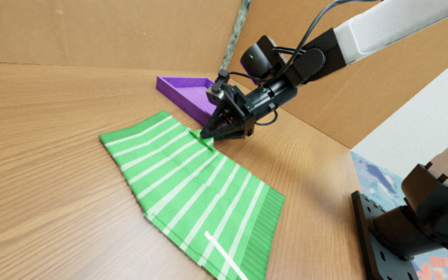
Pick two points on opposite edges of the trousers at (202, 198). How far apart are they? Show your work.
Actual span ≈ 30.4 cm
Opposite edges: (119, 129), (269, 253)
Apparent span = √((269 - 119)² + (253 - 129)²) = 195 px
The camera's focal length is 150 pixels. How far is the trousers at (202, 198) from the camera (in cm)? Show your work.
Depth = focal length × actual span / apparent span = 150 × 30.4 / 195 = 23.4 cm
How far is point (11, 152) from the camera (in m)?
0.184
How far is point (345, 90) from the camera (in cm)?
62.2
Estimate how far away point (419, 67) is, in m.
0.501
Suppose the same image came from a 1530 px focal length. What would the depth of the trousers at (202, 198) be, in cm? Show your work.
Depth = focal length × actual span / apparent span = 1530 × 30.4 / 195 = 238.5 cm
